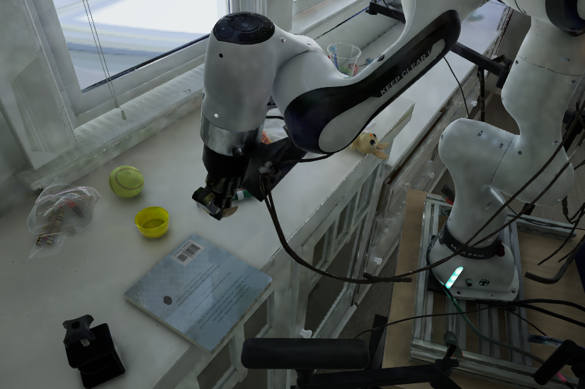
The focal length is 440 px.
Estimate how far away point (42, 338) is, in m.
0.652
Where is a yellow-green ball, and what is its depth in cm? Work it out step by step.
Position in the image: (123, 181)
Edges: (114, 193), (138, 170)
Size in the image = √((138 - 114)² + (193 - 170)²) = 33 px
True size ≈ 6.2 cm
Depth = focal length · true size / size in the image = 440 · 6.2 / 33 = 82.7 cm
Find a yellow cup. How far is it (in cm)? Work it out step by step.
Position in the image: (149, 224)
Edges: (151, 206), (151, 238)
Size in the image = 238 - 206 = 32 px
True size ≈ 6.1 cm
Depth = focal length · true size / size in the image = 440 · 6.1 / 32 = 83.9 cm
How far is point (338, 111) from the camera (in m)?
0.517
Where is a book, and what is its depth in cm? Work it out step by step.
Position in the image: (210, 304)
Edges: (171, 329), (223, 250)
Size in the image = √((223 - 171)² + (329 - 250)²) = 95 px
True size ≈ 16.3 cm
Depth = focal length · true size / size in the image = 440 · 16.3 / 95 = 75.5 cm
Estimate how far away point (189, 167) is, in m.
0.956
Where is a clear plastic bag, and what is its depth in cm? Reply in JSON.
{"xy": [47, 218], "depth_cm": 72.9}
